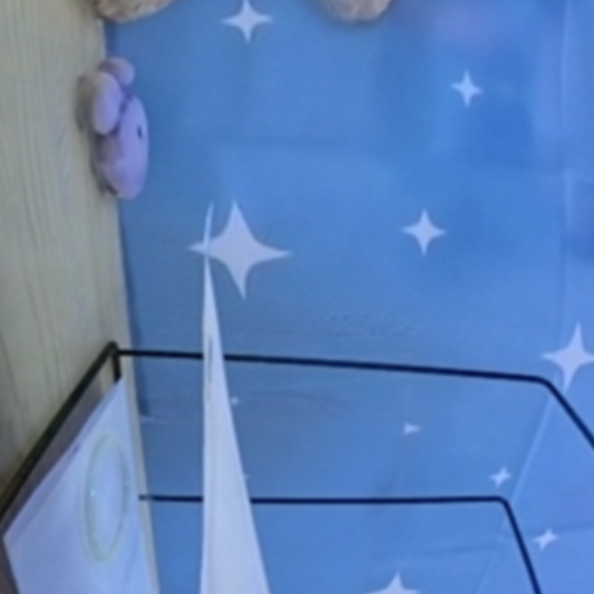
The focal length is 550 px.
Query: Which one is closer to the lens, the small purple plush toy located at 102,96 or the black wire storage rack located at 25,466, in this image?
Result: The black wire storage rack.
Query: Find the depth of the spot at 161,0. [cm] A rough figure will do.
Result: ~31 centimetres.
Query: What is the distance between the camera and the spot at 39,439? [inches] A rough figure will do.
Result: ~8 inches.
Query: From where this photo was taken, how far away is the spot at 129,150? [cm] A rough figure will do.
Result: ~31 centimetres.
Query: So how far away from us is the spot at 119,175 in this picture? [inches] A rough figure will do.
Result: ~13 inches.
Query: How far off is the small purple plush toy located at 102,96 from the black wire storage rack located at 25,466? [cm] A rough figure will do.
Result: ~21 centimetres.
